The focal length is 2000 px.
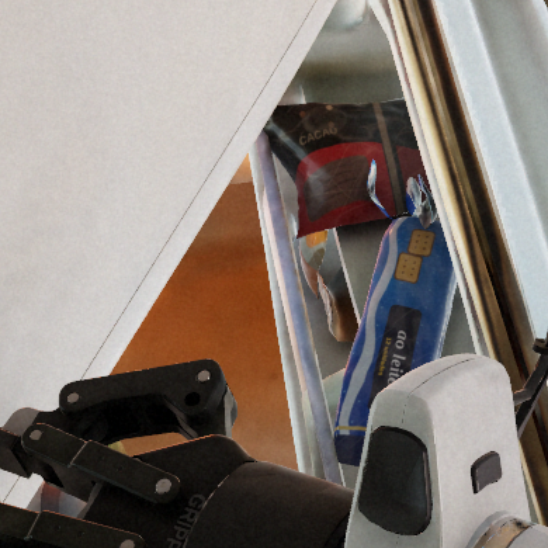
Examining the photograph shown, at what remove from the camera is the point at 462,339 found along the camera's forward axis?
43.91 inches

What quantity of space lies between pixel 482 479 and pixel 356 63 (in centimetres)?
63.1

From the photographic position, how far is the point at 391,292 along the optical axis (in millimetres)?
1086

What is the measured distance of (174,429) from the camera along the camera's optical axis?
0.72m

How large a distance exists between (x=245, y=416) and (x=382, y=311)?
39.40 inches

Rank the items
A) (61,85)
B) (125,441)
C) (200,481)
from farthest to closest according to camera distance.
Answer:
(125,441) → (61,85) → (200,481)

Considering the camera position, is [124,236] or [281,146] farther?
[281,146]

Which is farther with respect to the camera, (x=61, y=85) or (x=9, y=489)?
(x=9, y=489)

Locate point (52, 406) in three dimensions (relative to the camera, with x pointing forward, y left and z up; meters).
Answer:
(0.874, 0.096, -0.058)

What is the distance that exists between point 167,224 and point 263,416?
3.809 ft

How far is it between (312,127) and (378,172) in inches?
1.85

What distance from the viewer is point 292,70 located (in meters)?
1.01

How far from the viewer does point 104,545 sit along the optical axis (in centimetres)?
66.7

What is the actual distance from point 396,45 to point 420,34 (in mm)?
26

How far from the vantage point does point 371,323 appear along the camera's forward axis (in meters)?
1.08

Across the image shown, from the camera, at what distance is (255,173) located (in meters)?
1.30

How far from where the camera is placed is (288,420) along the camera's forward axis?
6.771ft

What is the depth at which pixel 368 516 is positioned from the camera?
0.60 metres

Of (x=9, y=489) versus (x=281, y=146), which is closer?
(x=9, y=489)

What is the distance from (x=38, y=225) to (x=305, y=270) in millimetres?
510

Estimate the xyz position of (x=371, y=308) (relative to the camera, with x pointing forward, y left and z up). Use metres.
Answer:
(1.084, -0.053, -0.019)

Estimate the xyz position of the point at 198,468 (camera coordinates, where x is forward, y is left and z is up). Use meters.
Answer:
(0.684, 0.026, -0.066)

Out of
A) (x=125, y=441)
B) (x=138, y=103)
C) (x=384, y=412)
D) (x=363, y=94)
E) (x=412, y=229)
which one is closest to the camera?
(x=384, y=412)
